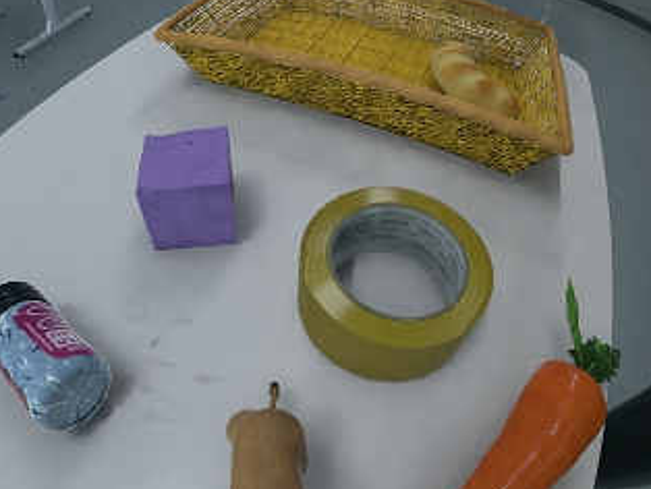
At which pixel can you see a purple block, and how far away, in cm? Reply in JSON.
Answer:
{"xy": [173, 206], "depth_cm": 26.4}

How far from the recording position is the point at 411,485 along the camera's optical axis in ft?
0.69

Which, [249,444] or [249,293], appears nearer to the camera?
[249,444]

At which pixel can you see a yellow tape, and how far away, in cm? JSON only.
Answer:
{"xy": [465, 280], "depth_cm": 24.0}

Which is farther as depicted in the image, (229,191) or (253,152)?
(253,152)

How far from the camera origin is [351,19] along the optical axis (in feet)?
1.85

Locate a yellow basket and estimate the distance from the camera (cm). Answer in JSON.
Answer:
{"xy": [301, 40], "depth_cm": 50.2}

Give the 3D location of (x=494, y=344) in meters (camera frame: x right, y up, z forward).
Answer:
(0.108, -0.063, 0.267)

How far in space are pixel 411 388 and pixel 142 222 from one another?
0.718 ft

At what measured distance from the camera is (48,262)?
27.9 cm

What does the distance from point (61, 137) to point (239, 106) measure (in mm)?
178

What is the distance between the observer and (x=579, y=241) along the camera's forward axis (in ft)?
1.08

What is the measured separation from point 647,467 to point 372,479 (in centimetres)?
36.9

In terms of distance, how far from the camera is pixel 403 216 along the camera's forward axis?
277 millimetres

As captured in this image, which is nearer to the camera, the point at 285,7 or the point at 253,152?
the point at 253,152

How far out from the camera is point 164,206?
262mm

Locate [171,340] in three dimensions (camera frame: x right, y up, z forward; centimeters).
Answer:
(-9.2, -5.8, 25.2)

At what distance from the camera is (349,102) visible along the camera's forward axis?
374 mm

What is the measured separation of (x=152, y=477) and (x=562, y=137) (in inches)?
13.94

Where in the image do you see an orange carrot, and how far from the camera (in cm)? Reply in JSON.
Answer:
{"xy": [538, 463], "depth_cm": 18.0}

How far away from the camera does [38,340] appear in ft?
0.62
